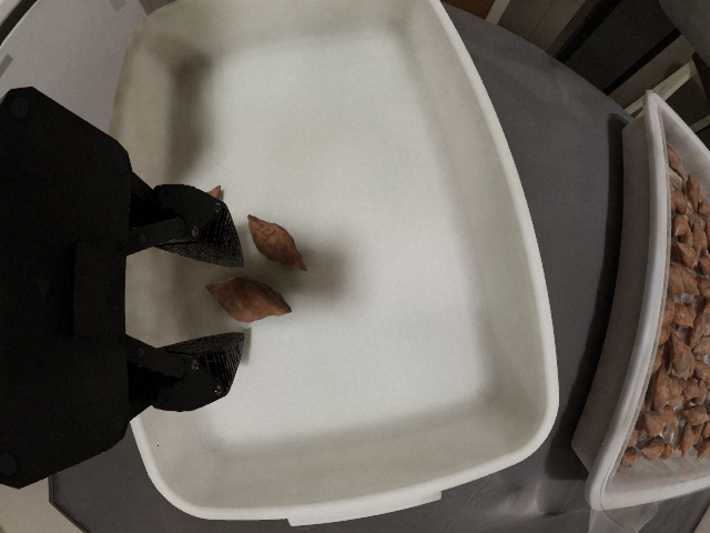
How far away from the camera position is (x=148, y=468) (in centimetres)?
13.3

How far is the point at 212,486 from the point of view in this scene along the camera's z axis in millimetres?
154

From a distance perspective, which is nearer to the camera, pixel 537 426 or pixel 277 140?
pixel 537 426

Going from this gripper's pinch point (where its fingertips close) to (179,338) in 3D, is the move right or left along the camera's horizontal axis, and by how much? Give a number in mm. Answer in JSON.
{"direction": "left", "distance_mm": 52}

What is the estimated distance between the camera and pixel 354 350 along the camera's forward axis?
21.8 cm

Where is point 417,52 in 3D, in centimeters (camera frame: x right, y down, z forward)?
(5.3, -18.2, 22.3)

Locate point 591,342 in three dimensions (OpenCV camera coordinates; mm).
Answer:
(219, 70, 230)

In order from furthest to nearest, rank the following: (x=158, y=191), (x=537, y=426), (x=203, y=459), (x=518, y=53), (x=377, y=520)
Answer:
(x=518, y=53) → (x=377, y=520) → (x=203, y=459) → (x=537, y=426) → (x=158, y=191)

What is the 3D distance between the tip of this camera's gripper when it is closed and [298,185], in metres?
0.095

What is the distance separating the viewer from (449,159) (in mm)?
222

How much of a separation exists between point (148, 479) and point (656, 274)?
18.10 inches

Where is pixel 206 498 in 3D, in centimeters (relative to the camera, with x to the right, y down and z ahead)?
(-9.1, 14.2, 14.3)

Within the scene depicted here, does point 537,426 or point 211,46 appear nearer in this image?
point 537,426

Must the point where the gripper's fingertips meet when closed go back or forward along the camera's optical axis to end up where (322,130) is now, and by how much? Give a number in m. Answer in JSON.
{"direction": "forward", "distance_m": 0.040}

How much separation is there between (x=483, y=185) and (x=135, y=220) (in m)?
0.191

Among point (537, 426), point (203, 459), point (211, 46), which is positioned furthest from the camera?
point (211, 46)

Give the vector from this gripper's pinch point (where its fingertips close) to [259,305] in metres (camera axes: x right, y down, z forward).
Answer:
(0.013, 0.004, 0.003)

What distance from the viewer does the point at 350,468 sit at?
0.552 ft

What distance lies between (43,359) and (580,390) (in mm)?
341

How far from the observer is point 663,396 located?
17.6 cm

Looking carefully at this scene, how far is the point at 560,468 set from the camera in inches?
8.46

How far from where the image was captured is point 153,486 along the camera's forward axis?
0.196 m

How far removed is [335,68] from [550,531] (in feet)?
1.676

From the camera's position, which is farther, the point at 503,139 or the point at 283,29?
the point at 283,29

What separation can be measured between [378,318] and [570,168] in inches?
9.25

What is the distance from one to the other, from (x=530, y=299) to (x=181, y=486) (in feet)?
0.786

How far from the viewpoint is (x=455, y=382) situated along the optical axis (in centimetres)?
21.8
